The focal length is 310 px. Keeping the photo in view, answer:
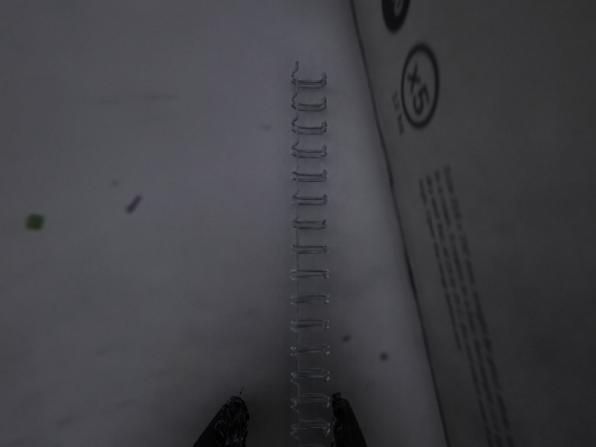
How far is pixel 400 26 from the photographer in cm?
8.7

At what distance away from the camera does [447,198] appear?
7.8 cm

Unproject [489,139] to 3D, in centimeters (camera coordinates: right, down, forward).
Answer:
(3.8, -1.6, 6.0)

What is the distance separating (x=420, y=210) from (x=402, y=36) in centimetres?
4.9

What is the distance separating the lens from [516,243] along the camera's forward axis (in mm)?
57

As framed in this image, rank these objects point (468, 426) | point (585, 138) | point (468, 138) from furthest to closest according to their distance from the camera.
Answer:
point (468, 426) → point (468, 138) → point (585, 138)

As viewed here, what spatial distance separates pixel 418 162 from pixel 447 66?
0.088ft

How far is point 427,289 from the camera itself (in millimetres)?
99

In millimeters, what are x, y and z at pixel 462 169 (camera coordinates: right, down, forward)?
(38, -12, 70)

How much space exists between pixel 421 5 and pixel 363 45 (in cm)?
4.2

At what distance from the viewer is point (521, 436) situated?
64mm

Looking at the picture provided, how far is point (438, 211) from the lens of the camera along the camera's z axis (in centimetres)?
8.3

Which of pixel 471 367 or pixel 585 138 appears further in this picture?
pixel 471 367

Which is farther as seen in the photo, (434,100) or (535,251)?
(434,100)

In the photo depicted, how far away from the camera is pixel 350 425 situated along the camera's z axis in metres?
0.080

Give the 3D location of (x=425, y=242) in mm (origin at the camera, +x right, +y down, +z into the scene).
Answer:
(41, 6, 94)

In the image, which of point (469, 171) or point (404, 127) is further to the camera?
point (404, 127)

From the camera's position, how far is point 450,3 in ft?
0.212

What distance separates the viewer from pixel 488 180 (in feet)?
0.203

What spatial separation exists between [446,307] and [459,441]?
0.158 feet

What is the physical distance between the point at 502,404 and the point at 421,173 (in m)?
0.063

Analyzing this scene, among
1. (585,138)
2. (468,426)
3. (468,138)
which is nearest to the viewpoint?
(585,138)
